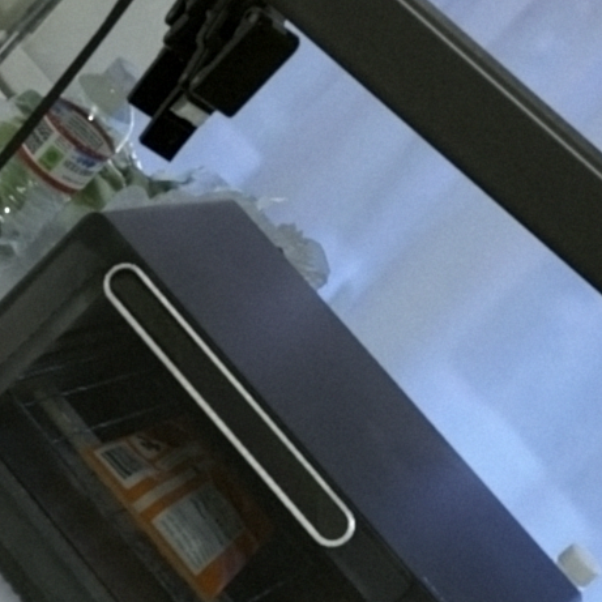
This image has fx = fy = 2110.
- How much distance separates the camera from pixel <512, 517>?
- Depth: 138 centimeters.
- Looking at this photo, is the black toaster oven @ <171, 542> or pixel <512, 80> farther from where the picture was taken?
- I think the black toaster oven @ <171, 542>.
- Estimate the camera's range to pixel <350, 472>.
- The camera is 123 centimeters from pixel <350, 472>.
- Depth ordering question: pixel <462, 571> in front of pixel <473, 103> relative to the camera?
- no
- How much distance separates the camera from pixel <361, 411>?
- 131 centimeters from the camera.
- Depth of pixel <414, 545> from the viewer?
- It's roughly 122 centimeters from the lens.
- Compute the norm of the vector from the black toaster oven @ <171, 542> to pixel <473, 103>.
- roughly 74 centimeters
